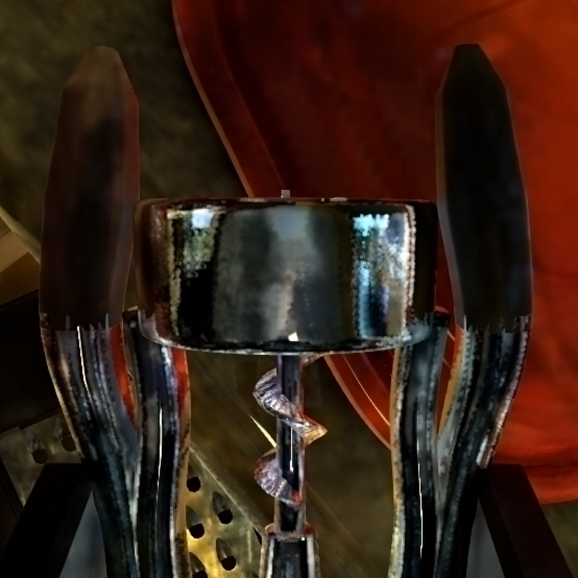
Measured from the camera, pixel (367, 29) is 189mm away.
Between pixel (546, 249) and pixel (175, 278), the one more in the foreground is pixel (175, 278).
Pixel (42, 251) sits 96mm from the camera.
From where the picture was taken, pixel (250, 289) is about 84mm away.
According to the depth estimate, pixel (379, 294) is 86mm from the camera.
